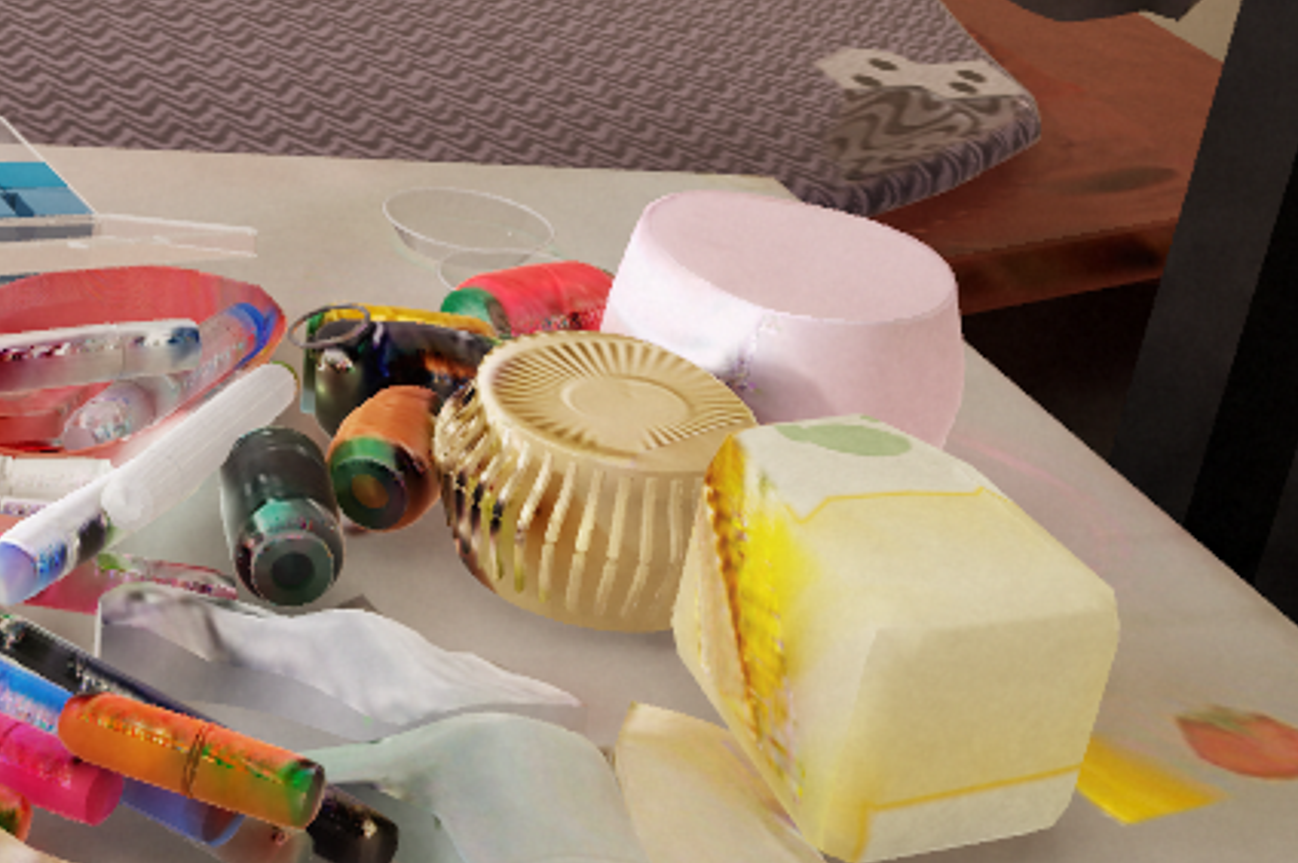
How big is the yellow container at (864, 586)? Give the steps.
Actual span ≈ 9.8 cm
Edges: (679, 585), (1098, 711)
Span in the image = sqrt((1098 - 679)^2 + (711 - 585)^2) = 438 px
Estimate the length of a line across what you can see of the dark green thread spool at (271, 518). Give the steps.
Actual span ≈ 2.6 cm
Edges: (225, 529), (336, 504)
Span in the image = sqrt((336 - 225)^2 + (529 - 504)^2) = 114 px
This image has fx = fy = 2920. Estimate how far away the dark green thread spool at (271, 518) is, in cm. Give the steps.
Depth = focal length * actual span / span in the image = 2920 * 2.6 / 114 = 66.6 cm
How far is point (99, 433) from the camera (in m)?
0.696
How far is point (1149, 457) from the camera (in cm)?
117.2
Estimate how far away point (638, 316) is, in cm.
75.2
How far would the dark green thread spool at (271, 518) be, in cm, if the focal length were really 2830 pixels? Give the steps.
Depth = focal length * actual span / span in the image = 2830 * 2.6 / 114 = 64.5 cm
